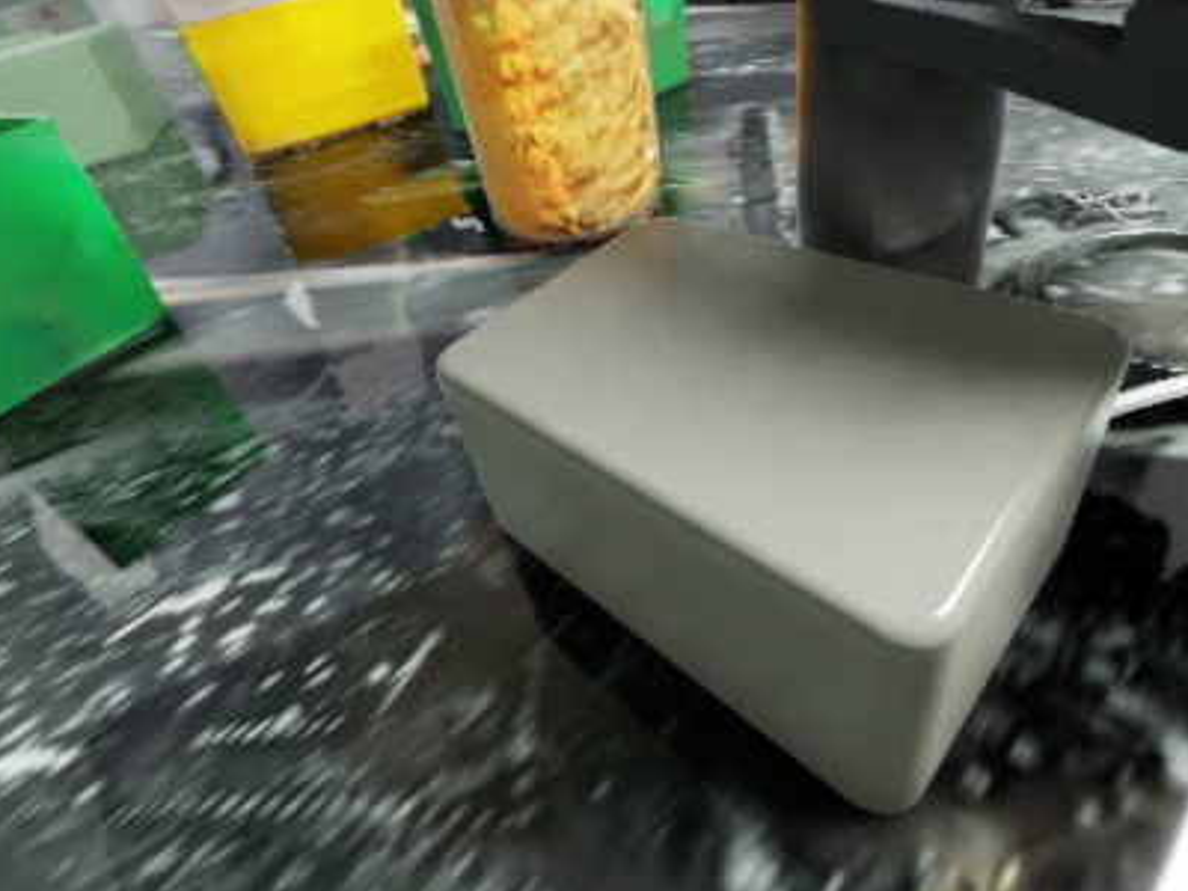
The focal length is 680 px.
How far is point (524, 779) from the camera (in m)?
0.120
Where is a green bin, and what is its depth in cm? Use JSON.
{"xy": [40, 286], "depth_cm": 26.0}
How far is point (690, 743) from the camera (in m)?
0.120
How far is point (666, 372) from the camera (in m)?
0.122
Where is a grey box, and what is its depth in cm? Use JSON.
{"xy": [791, 491], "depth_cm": 9.5}
